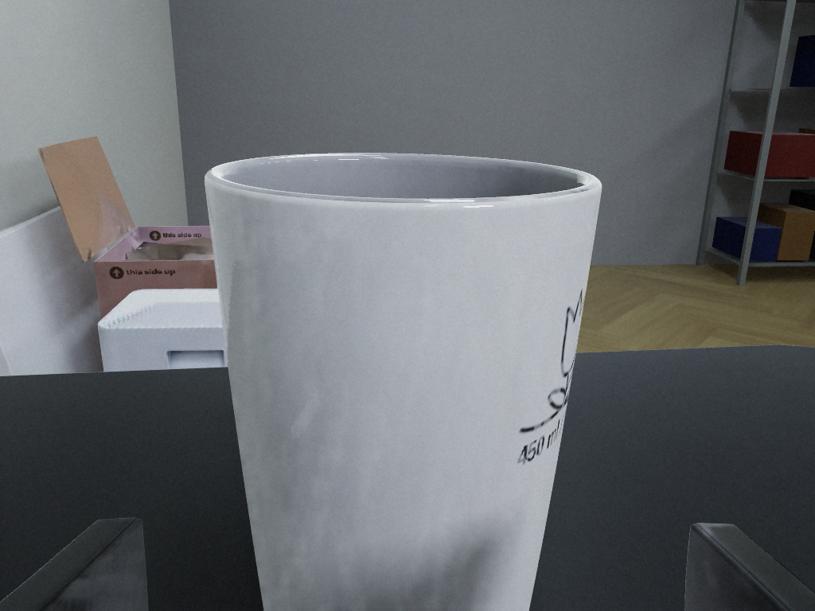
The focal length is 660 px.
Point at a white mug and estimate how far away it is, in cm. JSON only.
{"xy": [403, 337], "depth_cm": 11.4}
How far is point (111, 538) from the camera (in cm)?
9.5
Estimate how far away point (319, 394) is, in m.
0.121
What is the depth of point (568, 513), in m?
0.239
